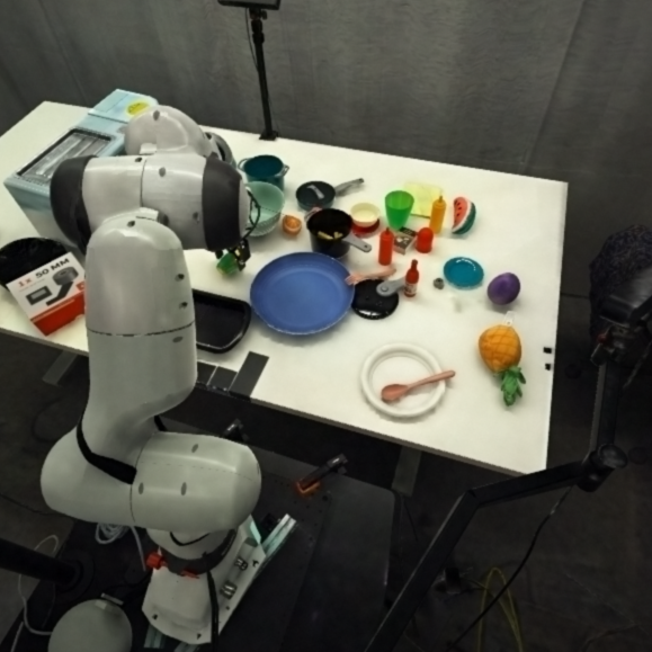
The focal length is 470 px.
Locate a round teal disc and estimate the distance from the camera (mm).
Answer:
[454, 268], 1191 mm

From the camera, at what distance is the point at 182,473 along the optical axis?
50.9cm

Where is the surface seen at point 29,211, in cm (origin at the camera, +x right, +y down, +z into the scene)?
(-75.1, -29.1, 120.2)

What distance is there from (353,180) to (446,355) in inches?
24.37

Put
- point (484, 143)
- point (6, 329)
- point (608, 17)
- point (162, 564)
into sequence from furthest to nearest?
1. point (484, 143)
2. point (608, 17)
3. point (6, 329)
4. point (162, 564)

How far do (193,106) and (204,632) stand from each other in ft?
5.756

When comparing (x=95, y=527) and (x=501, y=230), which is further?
(x=501, y=230)

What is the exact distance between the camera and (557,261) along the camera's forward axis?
1.194 meters

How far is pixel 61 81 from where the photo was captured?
1894 mm

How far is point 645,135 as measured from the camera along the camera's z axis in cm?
147.1

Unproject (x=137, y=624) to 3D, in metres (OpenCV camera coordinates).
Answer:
(-0.317, 0.504, 0.790)

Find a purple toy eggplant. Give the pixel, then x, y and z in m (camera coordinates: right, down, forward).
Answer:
[508,283], at (0.418, -0.098, 1.078)

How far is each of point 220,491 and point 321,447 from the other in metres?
1.260

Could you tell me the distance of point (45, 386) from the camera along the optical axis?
193.6 centimetres

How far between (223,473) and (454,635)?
1.246 meters

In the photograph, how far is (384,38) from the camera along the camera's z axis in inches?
57.28

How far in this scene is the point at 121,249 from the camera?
44.8 centimetres

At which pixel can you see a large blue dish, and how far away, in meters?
[294, 307], 1.133 meters

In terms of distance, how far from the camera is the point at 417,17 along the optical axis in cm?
137.8

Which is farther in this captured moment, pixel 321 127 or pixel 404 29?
pixel 321 127
